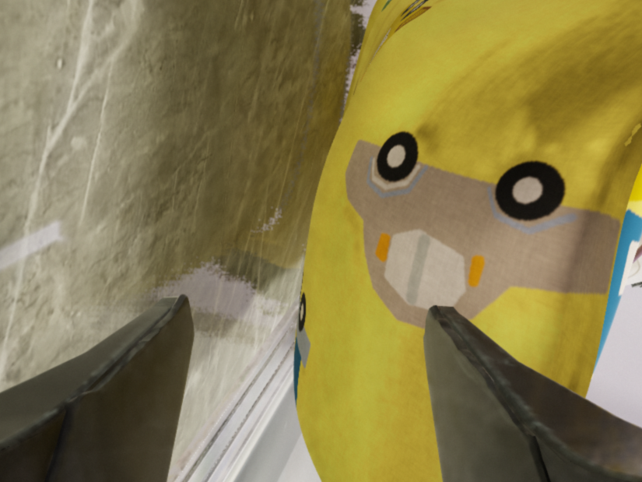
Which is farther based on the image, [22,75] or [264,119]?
[264,119]

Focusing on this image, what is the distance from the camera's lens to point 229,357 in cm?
46.9

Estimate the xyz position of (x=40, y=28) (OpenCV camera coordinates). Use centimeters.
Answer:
(-8.0, -6.1, 20.0)

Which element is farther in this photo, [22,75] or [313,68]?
[313,68]

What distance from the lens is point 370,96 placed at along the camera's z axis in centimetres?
25.1

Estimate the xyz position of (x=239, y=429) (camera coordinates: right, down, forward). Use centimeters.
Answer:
(-6.4, 14.9, 54.9)

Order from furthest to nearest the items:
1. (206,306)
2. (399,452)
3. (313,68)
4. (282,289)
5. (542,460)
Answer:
(282,289) → (313,68) → (206,306) → (399,452) → (542,460)

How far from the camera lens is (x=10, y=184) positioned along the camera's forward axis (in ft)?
0.67

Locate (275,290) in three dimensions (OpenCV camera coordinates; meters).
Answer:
(-0.036, 0.039, 0.553)

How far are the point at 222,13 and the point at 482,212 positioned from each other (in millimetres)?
178

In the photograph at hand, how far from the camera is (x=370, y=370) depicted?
0.782 feet

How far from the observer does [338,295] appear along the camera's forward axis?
24.3cm

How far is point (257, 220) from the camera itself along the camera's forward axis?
1.505ft

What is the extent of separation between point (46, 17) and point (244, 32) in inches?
6.48

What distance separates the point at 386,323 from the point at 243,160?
0.20 meters

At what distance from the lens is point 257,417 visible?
59.2 centimetres

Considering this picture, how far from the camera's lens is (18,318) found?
0.733 ft

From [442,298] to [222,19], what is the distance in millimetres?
182

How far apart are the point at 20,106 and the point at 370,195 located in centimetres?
10.8

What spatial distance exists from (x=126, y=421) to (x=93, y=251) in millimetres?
161

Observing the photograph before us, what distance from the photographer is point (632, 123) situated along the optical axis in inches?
7.35

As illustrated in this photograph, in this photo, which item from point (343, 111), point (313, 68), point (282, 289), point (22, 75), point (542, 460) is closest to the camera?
point (542, 460)

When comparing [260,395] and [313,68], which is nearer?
[313,68]
